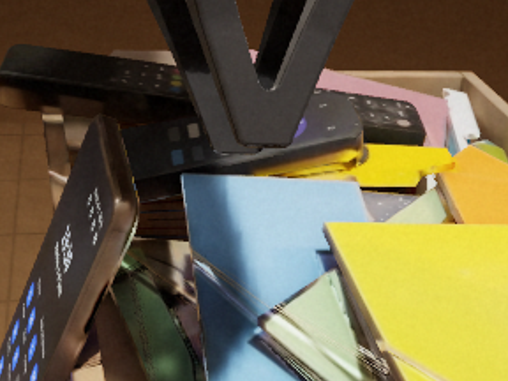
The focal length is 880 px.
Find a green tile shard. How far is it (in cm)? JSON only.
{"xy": [149, 341], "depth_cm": 38.7}
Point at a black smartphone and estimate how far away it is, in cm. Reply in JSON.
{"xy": [99, 182], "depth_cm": 30.2}
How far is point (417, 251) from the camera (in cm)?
38.9
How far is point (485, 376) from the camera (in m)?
0.332
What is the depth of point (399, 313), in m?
0.350
